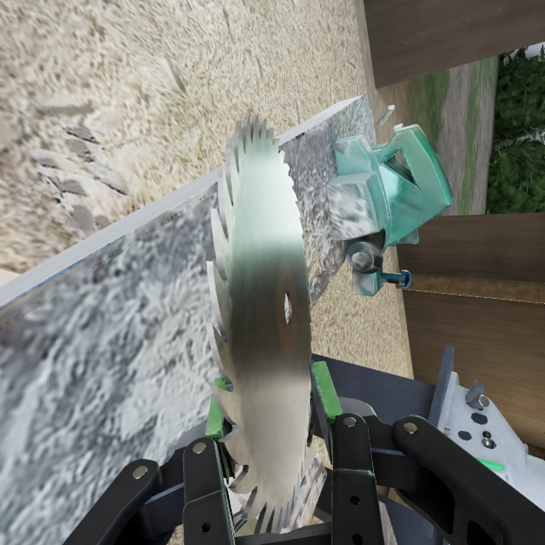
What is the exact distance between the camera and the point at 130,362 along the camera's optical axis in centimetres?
20.5

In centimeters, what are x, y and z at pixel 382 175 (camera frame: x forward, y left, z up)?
(41.6, -14.8, 13.0)

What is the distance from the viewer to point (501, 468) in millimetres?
417

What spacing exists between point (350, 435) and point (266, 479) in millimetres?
81

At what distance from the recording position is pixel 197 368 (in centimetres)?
25.1

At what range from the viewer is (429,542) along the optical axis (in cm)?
82.6

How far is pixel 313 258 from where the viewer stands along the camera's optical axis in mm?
391

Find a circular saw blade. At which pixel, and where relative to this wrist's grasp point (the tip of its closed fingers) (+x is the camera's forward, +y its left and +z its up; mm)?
[255,229], offset (16, 9, 80)

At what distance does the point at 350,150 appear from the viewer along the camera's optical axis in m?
0.399

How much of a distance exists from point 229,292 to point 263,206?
3.19 inches

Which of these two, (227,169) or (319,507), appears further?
(319,507)

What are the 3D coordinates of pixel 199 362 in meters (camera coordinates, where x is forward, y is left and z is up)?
(0.253, 0.059, -0.073)

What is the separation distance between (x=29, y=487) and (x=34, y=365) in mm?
66

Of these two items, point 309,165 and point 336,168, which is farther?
point 336,168

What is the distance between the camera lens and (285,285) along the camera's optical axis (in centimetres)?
24.0

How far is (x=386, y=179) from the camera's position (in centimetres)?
41.6

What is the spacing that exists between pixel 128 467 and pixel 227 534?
0.151ft

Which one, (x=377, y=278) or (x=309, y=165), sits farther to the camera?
(x=377, y=278)
